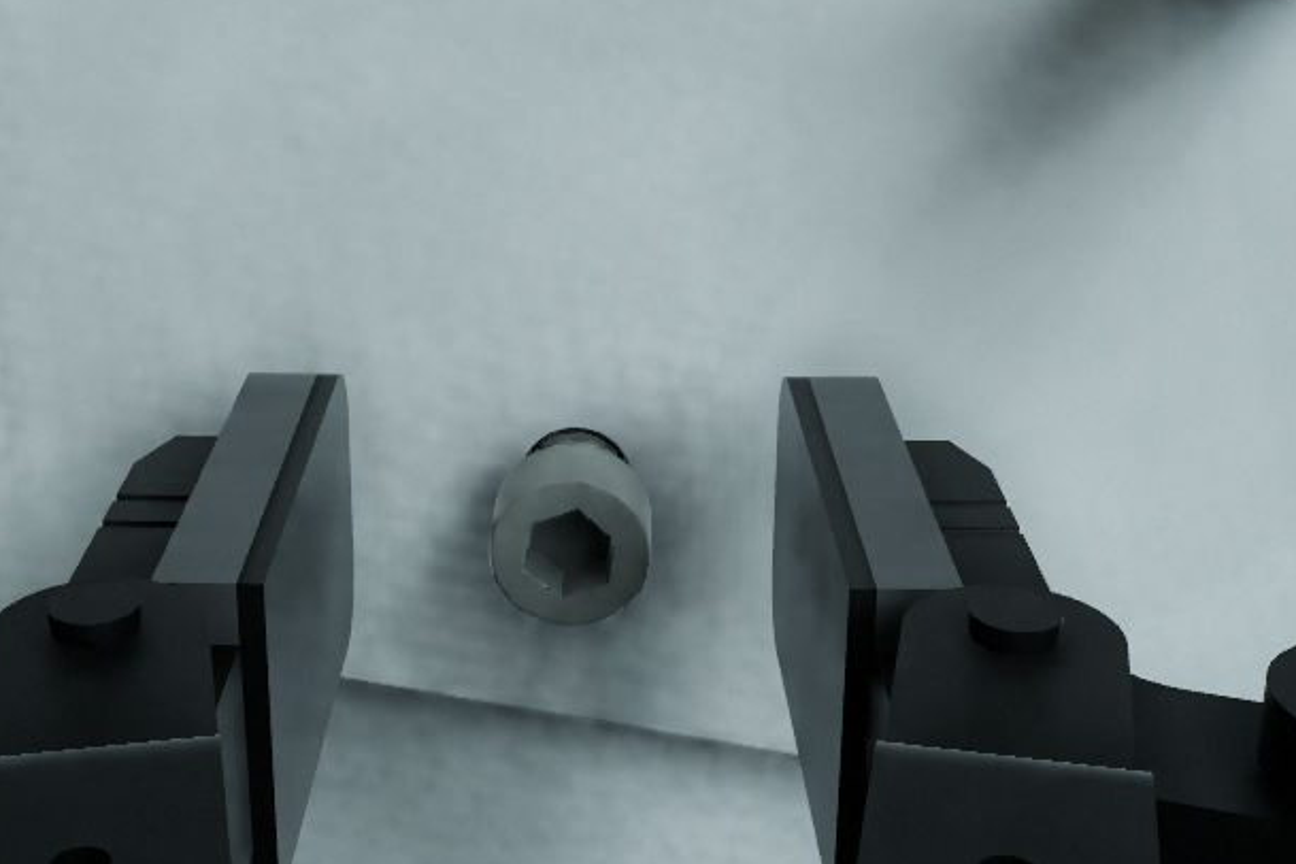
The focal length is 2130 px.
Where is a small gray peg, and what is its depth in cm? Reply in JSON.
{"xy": [599, 550], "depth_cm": 16.7}
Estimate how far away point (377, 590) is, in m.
0.180
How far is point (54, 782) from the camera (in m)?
0.092
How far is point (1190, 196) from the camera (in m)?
0.165
